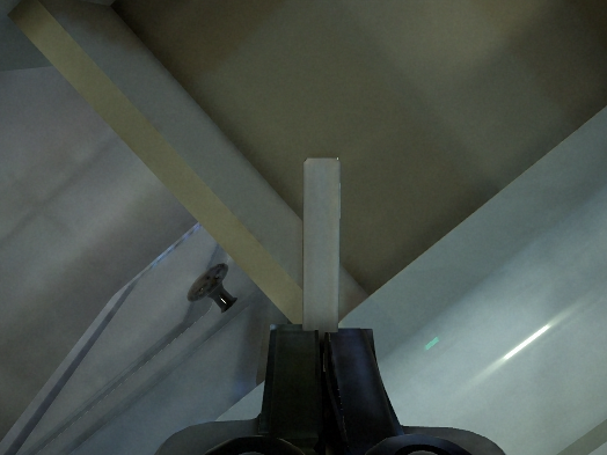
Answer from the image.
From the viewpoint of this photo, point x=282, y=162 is 13.8 inches away.
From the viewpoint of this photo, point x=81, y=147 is 43.0 inches away.
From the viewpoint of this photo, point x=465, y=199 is 14.0 inches away.
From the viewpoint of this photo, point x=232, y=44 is 13.3 inches away.
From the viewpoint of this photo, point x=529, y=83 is 13.4 inches away.
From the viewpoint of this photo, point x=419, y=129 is 13.6 inches away.
